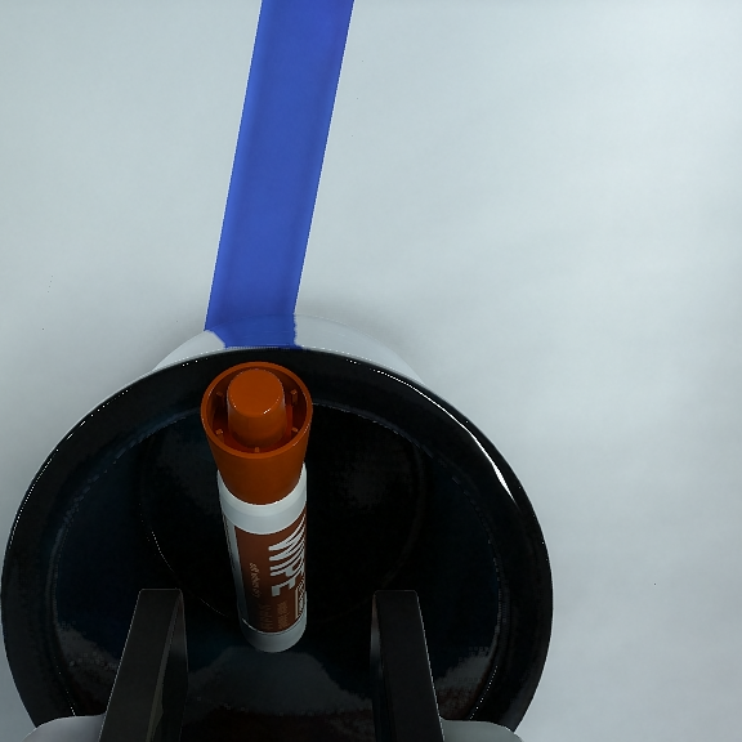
From the end effector fingertips to the brown marker at pixel [276, 581] it is 4.1 cm.
Measured from the fingertips, pixel [580, 505] is 13.5 cm away.
To grasp pixel [544, 738], the jaws have to slide right.
Horizontally, pixel [554, 367] is offset from the gripper to the right.
Along the tool axis, pixel [544, 738] sits beyond the tool tip by 8.0 cm.
